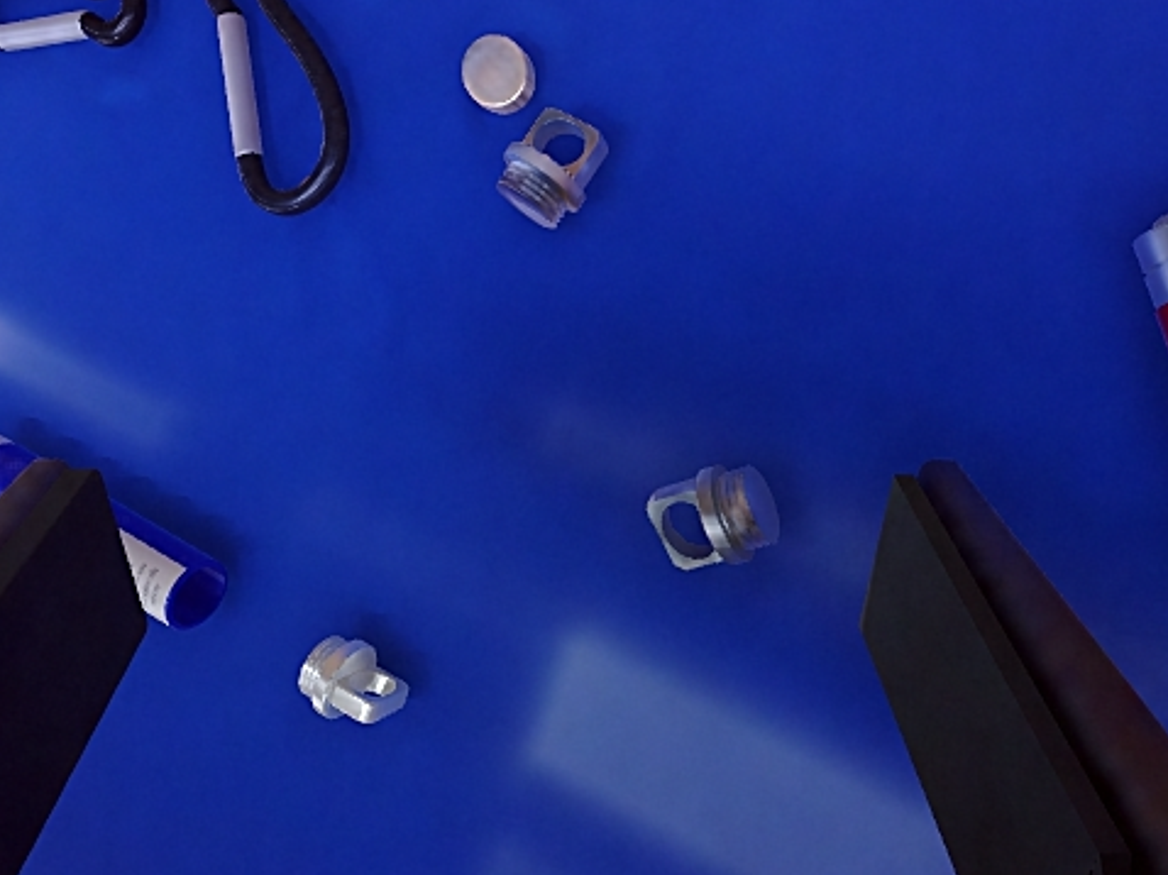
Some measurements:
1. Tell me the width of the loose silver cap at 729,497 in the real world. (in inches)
Around 0.6in
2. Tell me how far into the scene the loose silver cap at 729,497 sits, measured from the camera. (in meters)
Around 0.115m
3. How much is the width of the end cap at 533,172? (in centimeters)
Around 1.2cm
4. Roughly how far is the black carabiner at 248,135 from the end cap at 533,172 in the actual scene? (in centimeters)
Around 5.7cm
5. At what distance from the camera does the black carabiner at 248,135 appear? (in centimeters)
Around 15.2cm
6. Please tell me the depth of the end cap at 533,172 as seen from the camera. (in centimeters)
Around 12.3cm
